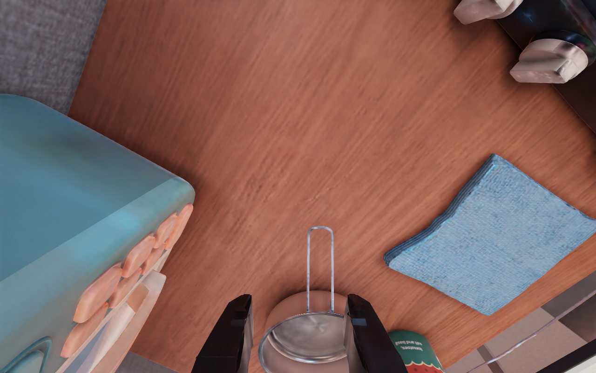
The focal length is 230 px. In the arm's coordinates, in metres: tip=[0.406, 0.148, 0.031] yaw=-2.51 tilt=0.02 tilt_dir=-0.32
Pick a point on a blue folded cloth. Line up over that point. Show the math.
Blue folded cloth: at (484, 253)
Going straight down, the gripper lands at: (299, 237)
Offset right in the image ≈ 0.141 m
Offset up in the image ≈ -0.008 m
Image right, in the arm's axes = (cos(yaw), sin(yaw)) = (cos(-2.51), sin(-2.51)) = (-0.807, -0.590)
Image up, in the arm's axes = (-sin(yaw), cos(yaw)) = (0.590, -0.807)
Move = offset right × image right + offset up × image up = 0.141 × (-0.807, -0.590) + (-0.008) × (0.590, -0.807) = (-0.119, -0.077) m
Target = tip + move = (0.406, 0.148) + (-0.119, -0.077) = (0.287, 0.071) m
Length of the move = √((-0.119)² + (-0.077)²) = 0.142 m
Already lined up (within 0.02 m)? 0.142 ≥ 0.02, so no
